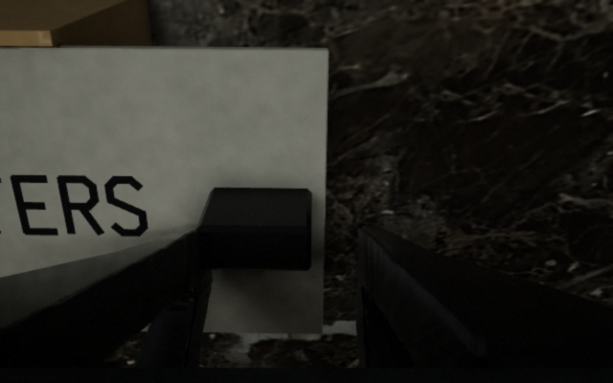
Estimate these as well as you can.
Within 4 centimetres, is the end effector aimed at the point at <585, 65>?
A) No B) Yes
A
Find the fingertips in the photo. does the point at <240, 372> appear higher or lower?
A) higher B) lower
B
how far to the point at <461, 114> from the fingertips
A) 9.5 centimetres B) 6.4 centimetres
A
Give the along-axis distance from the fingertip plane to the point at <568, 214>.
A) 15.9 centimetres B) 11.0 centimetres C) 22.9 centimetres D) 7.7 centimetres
D
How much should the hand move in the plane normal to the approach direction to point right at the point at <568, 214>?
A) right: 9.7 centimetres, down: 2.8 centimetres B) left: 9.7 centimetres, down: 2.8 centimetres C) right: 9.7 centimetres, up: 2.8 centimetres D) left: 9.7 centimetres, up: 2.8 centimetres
A
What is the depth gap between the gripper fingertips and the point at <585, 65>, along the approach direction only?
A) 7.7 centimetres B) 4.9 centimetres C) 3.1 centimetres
A
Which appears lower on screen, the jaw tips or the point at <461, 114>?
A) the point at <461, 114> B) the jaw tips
B
